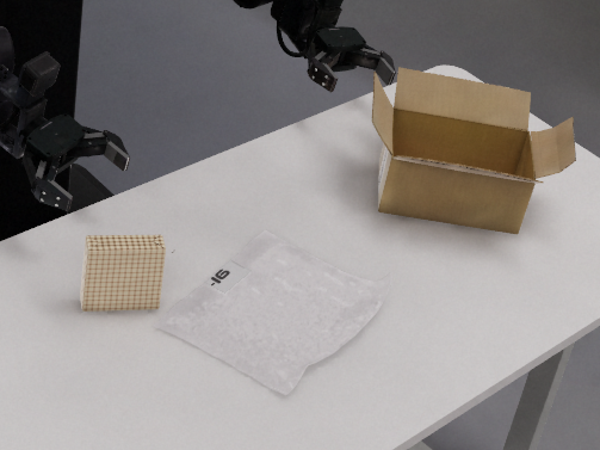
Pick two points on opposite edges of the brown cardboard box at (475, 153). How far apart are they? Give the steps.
Actual span ≈ 27.9 cm
Edges: (380, 138), (565, 168)
Apparent span = √((565 - 380)² + (168 - 138)²) = 187 px
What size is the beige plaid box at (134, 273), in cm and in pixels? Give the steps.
Actual span ≈ 10.3 cm
Edges: (82, 273), (163, 273)
Apparent span = 163 - 82 = 81 px
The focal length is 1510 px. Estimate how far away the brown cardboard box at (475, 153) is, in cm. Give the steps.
Depth = focal length · actual span / apparent span = 1510 · 27.9 / 187 = 225.3 cm
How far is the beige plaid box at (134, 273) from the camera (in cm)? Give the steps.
Depth = focal length · actual span / apparent span = 1510 · 10.3 / 81 = 192.0 cm
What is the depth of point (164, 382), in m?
1.911
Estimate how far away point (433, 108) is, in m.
2.337
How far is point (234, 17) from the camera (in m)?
4.275
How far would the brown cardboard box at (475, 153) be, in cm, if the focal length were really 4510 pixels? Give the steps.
Depth = focal length · actual span / apparent span = 4510 · 27.9 / 187 = 672.9 cm
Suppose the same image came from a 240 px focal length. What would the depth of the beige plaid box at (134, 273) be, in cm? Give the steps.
Depth = focal length · actual span / apparent span = 240 · 10.3 / 81 = 30.5 cm
